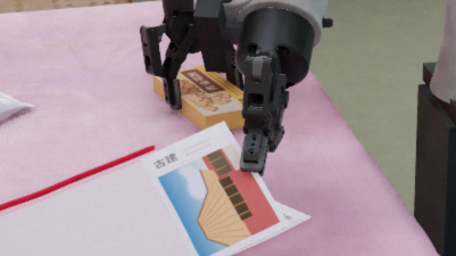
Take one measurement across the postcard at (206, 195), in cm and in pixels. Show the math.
True span ≈ 8.8 cm
Endpoints: (170, 215), (252, 172)
Span in the image = sqrt((252 - 170)^2 + (215 - 172)^2) = 93 px
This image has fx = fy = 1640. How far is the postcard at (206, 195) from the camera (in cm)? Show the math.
Depth = focal length * true span / span in the image = 1640 * 8.8 / 93 = 155.2 cm
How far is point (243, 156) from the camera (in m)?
1.556
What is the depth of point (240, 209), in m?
1.537
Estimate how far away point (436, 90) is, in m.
1.973
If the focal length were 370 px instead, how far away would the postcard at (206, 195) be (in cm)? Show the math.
Depth = focal length * true span / span in the image = 370 * 8.8 / 93 = 35.0 cm
